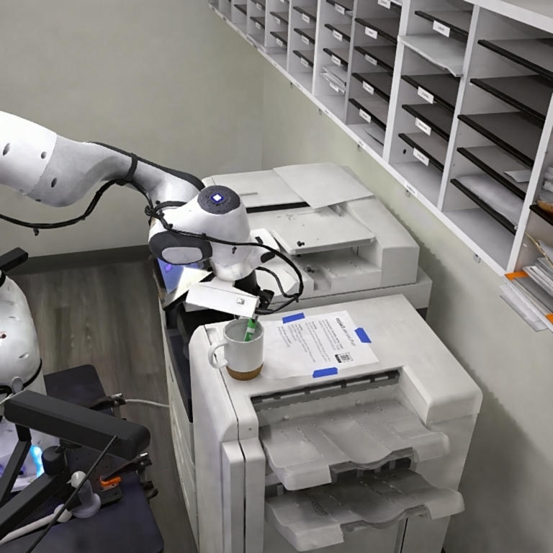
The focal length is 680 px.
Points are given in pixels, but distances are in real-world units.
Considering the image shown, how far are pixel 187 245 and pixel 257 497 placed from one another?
60.9cm

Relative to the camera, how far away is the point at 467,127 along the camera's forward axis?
4.080ft

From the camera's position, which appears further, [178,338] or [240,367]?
[178,338]

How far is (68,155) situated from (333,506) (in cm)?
85.0

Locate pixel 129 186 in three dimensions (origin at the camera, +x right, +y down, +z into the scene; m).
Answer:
(-0.263, -0.161, 1.213)

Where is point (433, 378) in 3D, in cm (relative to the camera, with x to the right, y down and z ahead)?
(35.3, 22.8, 151.4)

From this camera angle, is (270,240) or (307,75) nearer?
(270,240)

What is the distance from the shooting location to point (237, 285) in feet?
4.177

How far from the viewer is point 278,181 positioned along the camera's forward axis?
6.700 ft

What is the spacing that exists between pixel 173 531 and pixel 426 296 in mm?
1218

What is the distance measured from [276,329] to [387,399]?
0.313m

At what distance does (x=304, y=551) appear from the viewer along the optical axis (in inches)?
64.67

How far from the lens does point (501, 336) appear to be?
67.81 inches

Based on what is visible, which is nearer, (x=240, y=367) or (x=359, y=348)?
(x=240, y=367)

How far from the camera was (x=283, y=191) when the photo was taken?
1.988 metres

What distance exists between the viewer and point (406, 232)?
1817 millimetres

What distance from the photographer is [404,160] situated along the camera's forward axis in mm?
1535
